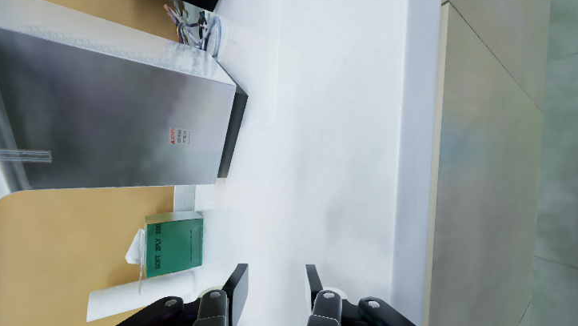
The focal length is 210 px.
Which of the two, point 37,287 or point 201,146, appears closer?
point 201,146

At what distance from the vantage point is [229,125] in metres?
0.331

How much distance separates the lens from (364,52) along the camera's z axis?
150mm

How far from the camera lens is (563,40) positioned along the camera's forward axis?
0.601 m

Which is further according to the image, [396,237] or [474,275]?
[474,275]

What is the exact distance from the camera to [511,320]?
1.326ft

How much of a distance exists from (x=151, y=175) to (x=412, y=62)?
13.61 inches

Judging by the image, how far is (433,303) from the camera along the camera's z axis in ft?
0.650

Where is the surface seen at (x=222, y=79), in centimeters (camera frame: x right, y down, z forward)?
(-9.3, -11.7, 29.6)

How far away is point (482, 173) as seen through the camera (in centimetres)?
26.5

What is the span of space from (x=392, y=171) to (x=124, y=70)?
0.934 feet

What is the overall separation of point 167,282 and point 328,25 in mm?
658

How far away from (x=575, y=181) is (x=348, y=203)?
2.815ft

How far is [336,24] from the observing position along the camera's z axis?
174 mm

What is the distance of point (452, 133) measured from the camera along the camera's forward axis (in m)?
0.205

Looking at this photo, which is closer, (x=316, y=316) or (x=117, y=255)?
(x=316, y=316)

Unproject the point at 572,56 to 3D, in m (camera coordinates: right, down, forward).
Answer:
(0.800, -0.301, 0.587)

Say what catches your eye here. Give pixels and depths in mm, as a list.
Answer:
- green tissue box (169, 238): 483 mm
